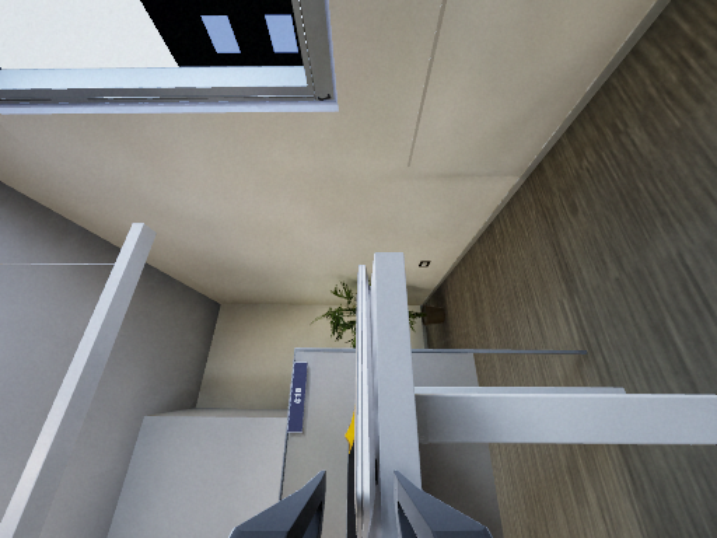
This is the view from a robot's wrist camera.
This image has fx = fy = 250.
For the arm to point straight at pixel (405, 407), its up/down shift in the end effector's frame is 3 centimetres up.
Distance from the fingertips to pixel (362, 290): 15 centimetres.
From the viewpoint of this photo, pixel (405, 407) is 17 centimetres away.
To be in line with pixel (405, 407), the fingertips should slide 3 centimetres right.
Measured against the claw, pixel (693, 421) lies right.
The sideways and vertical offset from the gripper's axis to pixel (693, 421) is 39 centimetres right and 4 centimetres down.
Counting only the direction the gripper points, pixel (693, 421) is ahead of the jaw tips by 16 centimetres.
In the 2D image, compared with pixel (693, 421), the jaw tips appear lower.
